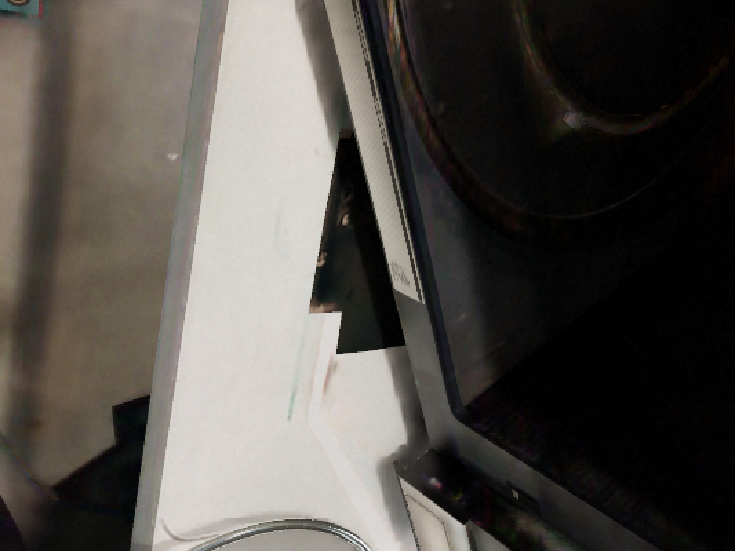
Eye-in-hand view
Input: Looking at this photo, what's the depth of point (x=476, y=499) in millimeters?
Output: about 496 millimeters
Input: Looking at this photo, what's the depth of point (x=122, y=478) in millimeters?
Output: about 1361 millimeters
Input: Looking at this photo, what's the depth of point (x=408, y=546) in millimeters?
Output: about 610 millimeters
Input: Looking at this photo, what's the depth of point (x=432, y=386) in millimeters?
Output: about 492 millimeters
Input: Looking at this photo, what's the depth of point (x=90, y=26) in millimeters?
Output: about 1096 millimeters
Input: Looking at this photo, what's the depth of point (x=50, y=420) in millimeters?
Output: about 1248 millimeters
